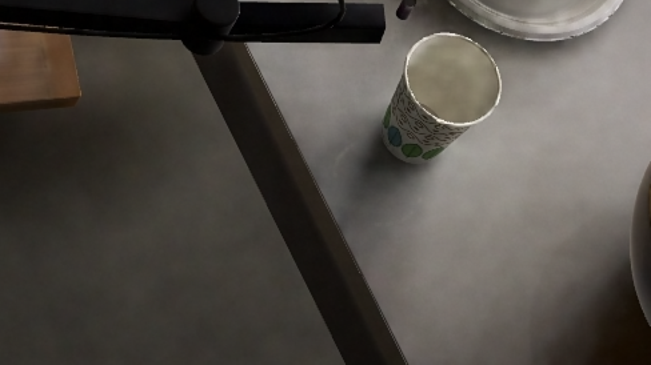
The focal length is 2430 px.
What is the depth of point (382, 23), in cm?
175.0
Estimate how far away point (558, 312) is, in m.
2.149
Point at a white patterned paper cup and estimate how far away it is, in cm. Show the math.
Pixel: (426, 91)
Edges: (397, 84), (485, 118)
Size in the image = sqrt((485 - 397)^2 + (118 - 84)^2) = 94 px
True size: about 8.3 cm
Depth = focal length * true size / size in the image = 2430 * 8.3 / 94 = 214.6 cm
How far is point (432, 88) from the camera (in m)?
2.191
